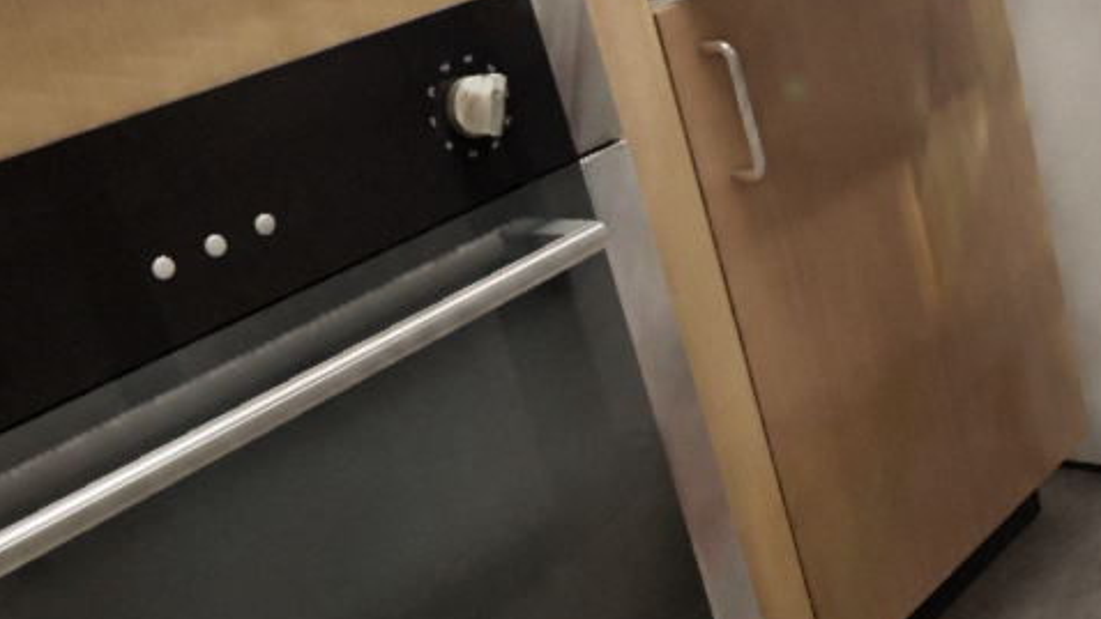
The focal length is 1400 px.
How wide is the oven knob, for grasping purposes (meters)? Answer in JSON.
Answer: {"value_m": 0.034}
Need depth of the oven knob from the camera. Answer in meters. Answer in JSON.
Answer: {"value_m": 0.839}
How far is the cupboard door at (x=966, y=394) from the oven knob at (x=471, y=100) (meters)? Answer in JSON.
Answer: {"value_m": 0.639}
